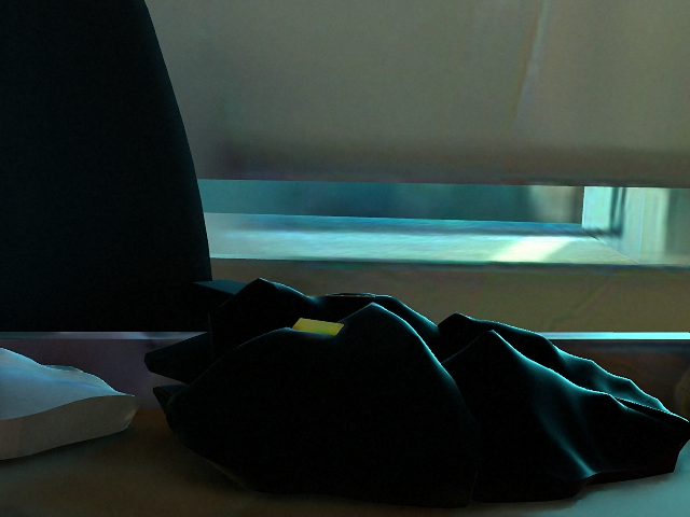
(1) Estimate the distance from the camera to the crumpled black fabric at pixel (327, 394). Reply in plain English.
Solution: The depth is 1.80 meters.
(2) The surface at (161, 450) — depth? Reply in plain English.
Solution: Somewhere near 1.89 meters.
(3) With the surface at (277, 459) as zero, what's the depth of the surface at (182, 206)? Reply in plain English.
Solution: The surface at (182, 206) is farther by 0.79 meters.
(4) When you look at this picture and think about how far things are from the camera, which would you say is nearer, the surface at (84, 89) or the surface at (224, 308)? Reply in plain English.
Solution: The surface at (224, 308) is closest.
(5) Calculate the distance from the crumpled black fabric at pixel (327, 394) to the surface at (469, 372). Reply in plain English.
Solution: Approximately 0.13 meters.
